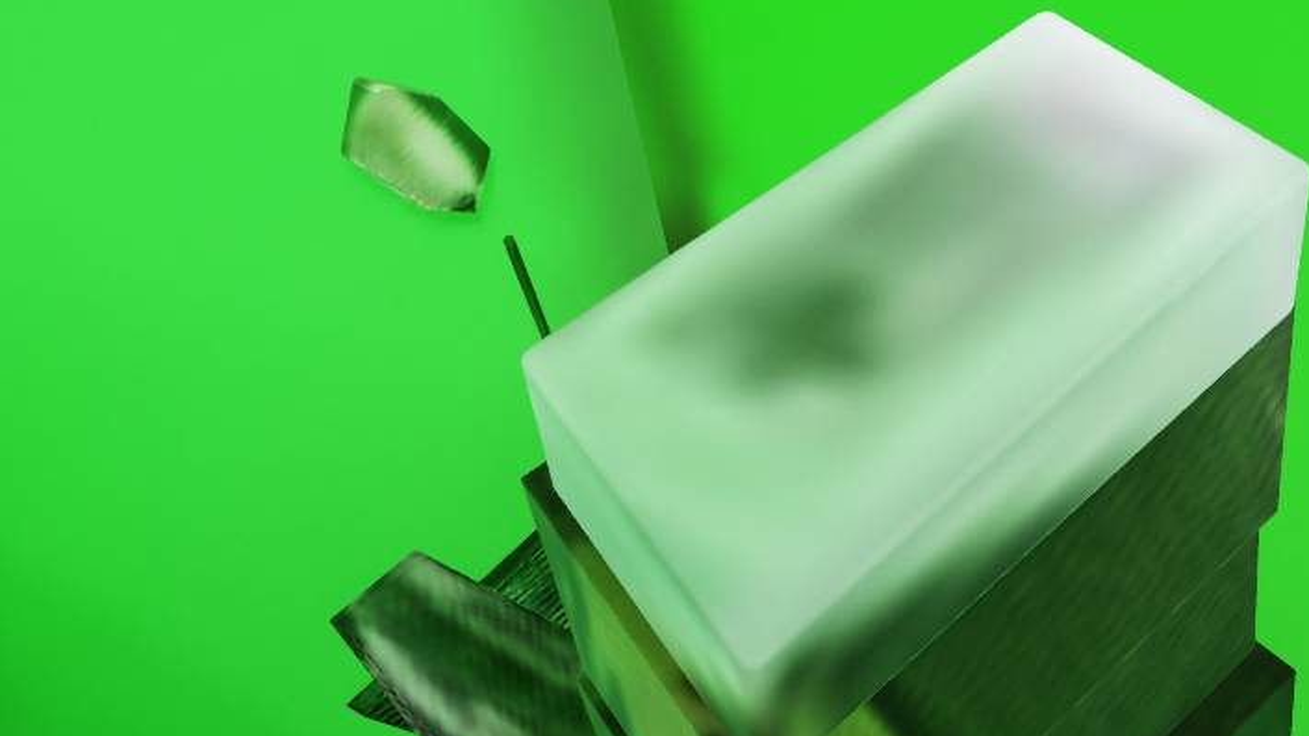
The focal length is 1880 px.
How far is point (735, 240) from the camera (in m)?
0.446
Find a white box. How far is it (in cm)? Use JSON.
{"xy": [790, 553], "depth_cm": 39.4}
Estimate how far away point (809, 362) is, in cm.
42.3
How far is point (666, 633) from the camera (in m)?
0.428
